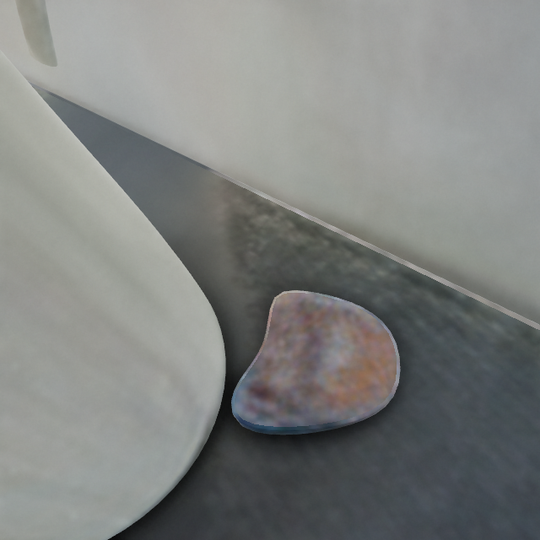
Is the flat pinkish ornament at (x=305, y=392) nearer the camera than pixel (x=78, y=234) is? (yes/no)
No.

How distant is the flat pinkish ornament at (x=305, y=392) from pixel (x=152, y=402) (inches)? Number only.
2.4

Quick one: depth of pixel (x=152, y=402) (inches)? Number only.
4.2

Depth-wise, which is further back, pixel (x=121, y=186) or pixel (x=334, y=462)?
pixel (x=121, y=186)

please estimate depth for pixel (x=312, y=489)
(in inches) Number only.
5.4

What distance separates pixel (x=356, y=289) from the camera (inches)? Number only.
6.9

